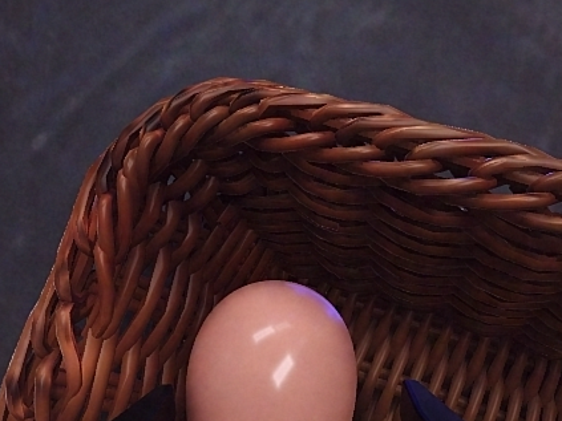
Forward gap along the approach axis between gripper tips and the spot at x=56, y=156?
0.093 meters.
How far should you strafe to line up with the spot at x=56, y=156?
0.096 meters to the left.
